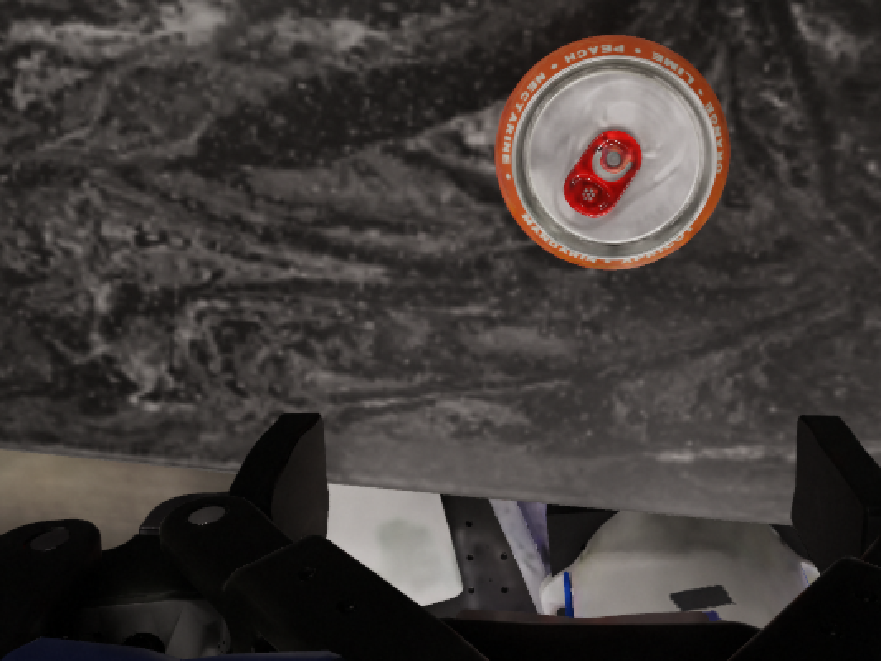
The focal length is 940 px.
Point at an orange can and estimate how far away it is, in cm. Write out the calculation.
Position in the image: (567, 144)
Edges: (529, 235), (695, 68)
Size in the image = sqrt((695 - 529)^2 + (235 - 68)^2) = 235 px
True size: about 6.5 cm
Depth = focal length * true size / size in the image = 940 * 6.5 / 235 = 26.0 cm
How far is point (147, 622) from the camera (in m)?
0.12
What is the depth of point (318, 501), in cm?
16.4
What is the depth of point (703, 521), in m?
0.57
